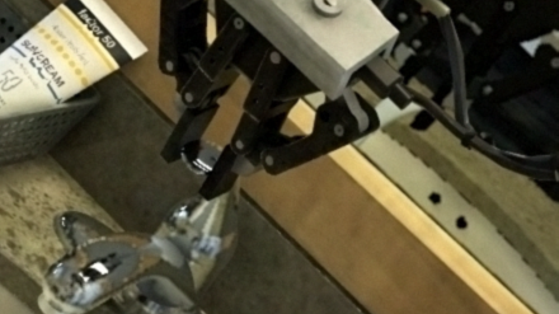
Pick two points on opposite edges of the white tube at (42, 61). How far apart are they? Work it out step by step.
Real size ≈ 4.9 cm
Edge pixels: (22, 36), (71, 96)
Size in pixels = √((71 - 22)² + (96 - 36)²) = 77 px
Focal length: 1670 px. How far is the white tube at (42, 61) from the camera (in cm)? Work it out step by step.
Distance = focal length × real size / size in pixels = 1670 × 4.9 / 77 = 106.3 cm
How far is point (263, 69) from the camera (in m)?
0.814
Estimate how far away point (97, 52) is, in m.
1.023
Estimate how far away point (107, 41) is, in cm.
102.9
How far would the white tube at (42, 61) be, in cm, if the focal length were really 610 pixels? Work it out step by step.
Distance = focal length × real size / size in pixels = 610 × 4.9 / 77 = 38.8 cm
